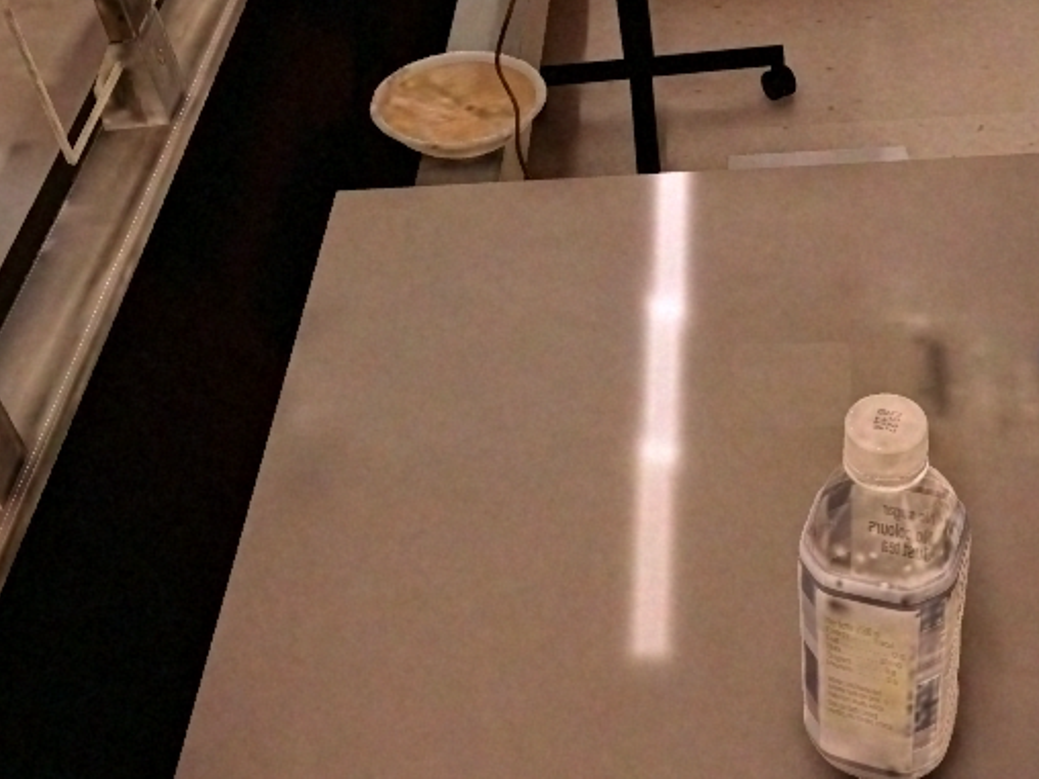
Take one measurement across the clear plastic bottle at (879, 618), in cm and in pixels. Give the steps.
True span ≈ 6.3 cm
Edges: (799, 613), (961, 625)
Span in the image = sqrt((961 - 799)^2 + (625 - 613)^2) = 162 px
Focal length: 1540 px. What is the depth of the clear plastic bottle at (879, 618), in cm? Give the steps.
Distance from the camera = focal length * true span / span in the image = 1540 * 6.3 / 162 = 59.9 cm
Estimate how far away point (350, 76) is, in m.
1.751
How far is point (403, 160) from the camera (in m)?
1.986
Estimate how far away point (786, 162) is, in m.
2.359
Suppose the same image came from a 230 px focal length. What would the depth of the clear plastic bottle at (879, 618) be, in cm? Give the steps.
Distance from the camera = focal length * true span / span in the image = 230 * 6.3 / 162 = 8.9 cm
